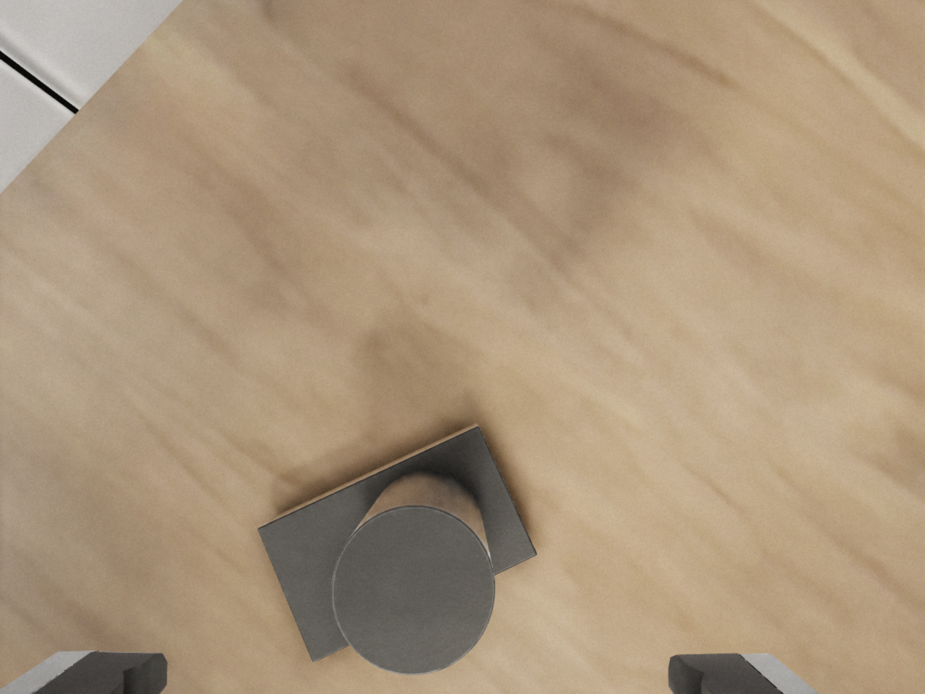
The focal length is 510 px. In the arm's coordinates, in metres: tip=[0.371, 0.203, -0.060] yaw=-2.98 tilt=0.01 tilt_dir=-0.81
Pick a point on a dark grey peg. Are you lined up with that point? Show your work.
Dark grey peg: pixel (429, 564)
Going straight down, the gripper lands at: (429, 611)
Error right in the image ~ 0.001 m
Error up in the image ~ 0.010 m
Image right, in the arm's axes = (cos(yaw), sin(yaw)) = (cos(-2.98), sin(-2.98)) = (-0.987, -0.161)
Image up, in the arm's axes = (-sin(yaw), cos(yaw)) = (0.161, -0.987)
Move = error right * image right + error up * image up = 0.001 * (-0.987, -0.161) + 0.010 * (0.161, -0.987) = (0.001, -0.010) m
New position = tip + move = (0.371, 0.203) + (0.001, -0.010) = (0.372, 0.193) m
Distance to move = sqrt(0.001**2 + (-0.010)**2) = 0.010 m
Lined up (within 0.02 m)? 0.010 < 0.02, so yes
